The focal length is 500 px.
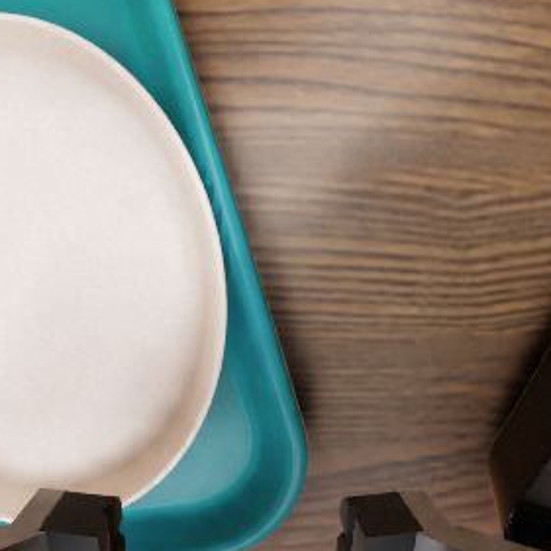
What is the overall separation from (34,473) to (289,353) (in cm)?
11.3

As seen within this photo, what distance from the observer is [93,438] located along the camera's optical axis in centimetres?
16.9

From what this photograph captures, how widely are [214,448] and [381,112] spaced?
12.7 cm

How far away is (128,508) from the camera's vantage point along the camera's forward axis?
0.588 feet

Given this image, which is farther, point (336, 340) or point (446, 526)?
point (336, 340)

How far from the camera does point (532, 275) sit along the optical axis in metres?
0.16

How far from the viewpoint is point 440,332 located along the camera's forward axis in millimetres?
164

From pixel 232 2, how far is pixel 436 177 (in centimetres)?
8.7

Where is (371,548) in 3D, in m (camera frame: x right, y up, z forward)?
(0.015, -0.041, 0.068)

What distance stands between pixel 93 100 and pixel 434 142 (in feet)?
0.36

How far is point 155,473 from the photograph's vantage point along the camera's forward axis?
0.15m

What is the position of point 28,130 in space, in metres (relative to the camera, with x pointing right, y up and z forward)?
(-0.082, 0.048, 0.149)

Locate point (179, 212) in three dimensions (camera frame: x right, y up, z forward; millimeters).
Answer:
(-30, 19, 152)

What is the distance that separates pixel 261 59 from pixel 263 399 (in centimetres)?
10.8

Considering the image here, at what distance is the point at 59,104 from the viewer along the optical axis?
0.15 m

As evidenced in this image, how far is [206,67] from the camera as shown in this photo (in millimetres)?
150

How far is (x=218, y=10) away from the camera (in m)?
0.15

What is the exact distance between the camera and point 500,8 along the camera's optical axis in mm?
142

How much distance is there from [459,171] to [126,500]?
0.504 ft

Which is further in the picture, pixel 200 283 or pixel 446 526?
pixel 200 283
